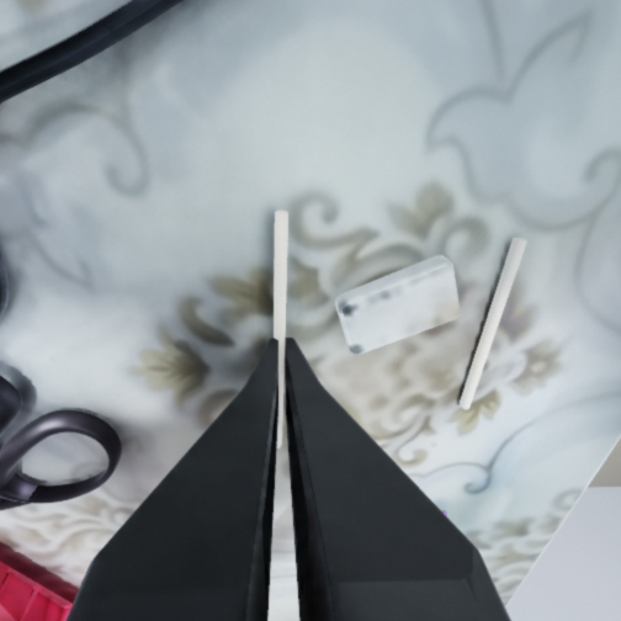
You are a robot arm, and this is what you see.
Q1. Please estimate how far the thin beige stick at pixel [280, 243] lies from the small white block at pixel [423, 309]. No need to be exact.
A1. The segment joining the thin beige stick at pixel [280, 243] and the small white block at pixel [423, 309] has a length of 6 centimeters.

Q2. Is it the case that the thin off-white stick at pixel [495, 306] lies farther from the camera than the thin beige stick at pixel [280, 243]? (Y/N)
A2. Y

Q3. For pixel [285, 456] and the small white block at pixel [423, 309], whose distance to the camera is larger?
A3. Of pixel [285, 456] and the small white block at pixel [423, 309], the one sitting further away is pixel [285, 456].

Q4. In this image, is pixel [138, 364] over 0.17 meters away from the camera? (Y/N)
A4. N

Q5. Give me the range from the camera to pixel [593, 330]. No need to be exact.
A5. Pixel [593, 330] lies at roughly 13 centimeters from the camera.

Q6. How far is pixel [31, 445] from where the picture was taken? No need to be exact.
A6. The depth of pixel [31, 445] is 12 centimeters.

